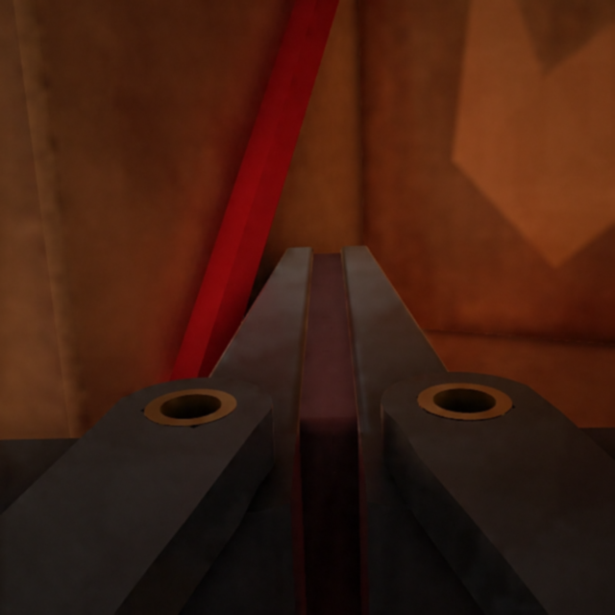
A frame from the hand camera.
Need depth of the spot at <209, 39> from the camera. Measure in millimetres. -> 103
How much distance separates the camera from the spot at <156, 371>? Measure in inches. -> 4
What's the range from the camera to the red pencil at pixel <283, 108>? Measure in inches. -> 4
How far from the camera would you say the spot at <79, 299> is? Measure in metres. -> 0.08
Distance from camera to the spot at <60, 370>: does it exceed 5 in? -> Nope.
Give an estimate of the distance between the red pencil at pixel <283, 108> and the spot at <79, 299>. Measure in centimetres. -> 5
